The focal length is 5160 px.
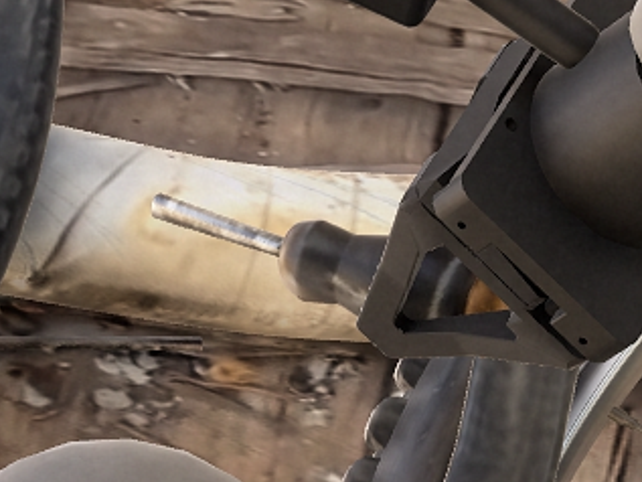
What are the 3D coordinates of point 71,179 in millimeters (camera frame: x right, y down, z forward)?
(-86, -21, 1779)

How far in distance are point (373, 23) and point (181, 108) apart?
0.092m

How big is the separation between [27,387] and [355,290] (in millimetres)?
347

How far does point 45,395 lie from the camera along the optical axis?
1765mm

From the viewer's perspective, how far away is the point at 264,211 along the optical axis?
1.775 metres

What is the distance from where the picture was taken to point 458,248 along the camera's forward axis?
1.376m

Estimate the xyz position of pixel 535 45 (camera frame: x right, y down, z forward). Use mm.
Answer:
(57, -52, 1362)

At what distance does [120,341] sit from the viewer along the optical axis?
1.781m

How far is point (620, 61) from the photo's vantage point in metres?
1.341

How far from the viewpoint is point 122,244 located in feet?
5.822

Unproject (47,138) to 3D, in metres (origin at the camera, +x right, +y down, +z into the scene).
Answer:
(-0.094, -0.035, 1.770)

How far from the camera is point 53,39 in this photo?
1.780 m

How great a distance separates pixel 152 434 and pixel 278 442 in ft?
0.140

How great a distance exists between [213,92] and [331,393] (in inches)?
6.81

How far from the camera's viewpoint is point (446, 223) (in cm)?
135.3

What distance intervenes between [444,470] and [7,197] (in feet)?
0.883

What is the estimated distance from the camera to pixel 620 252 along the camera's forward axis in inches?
53.87

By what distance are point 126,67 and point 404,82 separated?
10.3 centimetres
